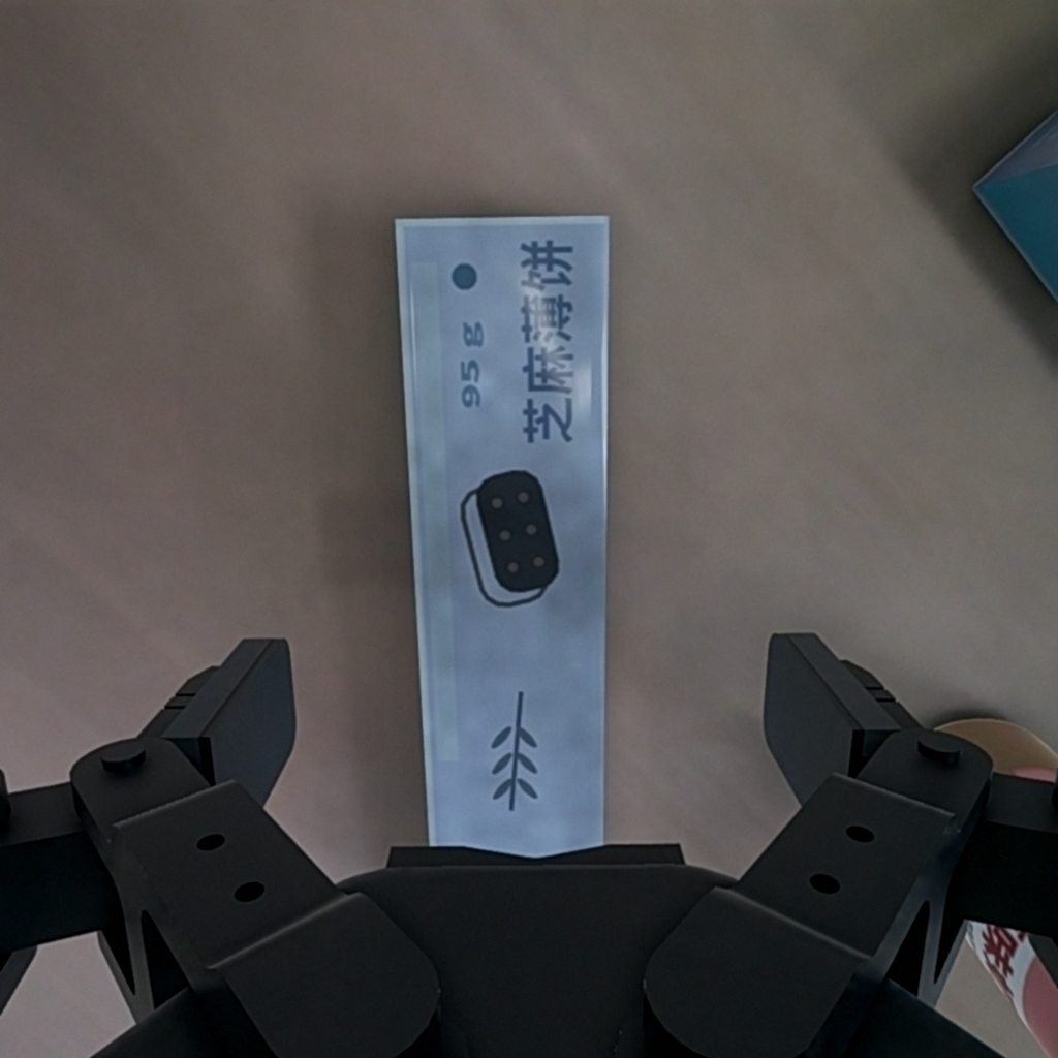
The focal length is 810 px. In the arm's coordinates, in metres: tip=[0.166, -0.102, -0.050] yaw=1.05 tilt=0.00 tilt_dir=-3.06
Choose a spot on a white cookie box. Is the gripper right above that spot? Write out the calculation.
White cookie box: at (469, 413)
Going straight down, the gripper lands at: (528, 604)
Gap right in the image ≈ -0.012 m
Gap up in the image ≈ 0.044 m
Image right, in the arm's axes = (cos(yaw), sin(yaw)) = (cos(1.05), sin(1.05)) = (0.498, 0.867)
Image up, in the arm's axes = (-sin(yaw), cos(yaw)) = (-0.867, 0.498)
Move = gap right * image right + gap up * image up = -0.012 * (0.498, 0.867) + 0.044 * (-0.867, 0.498) = (-0.044, 0.012) m
New position = tip + move = (0.166, -0.102) + (-0.044, 0.012) = (0.122, -0.090) m
Distance to move = sqrt((-0.044)^2 + 0.012^2) = 0.046 m
Lined up (within 0.02 m)? 0.046 >= 0.02, so no
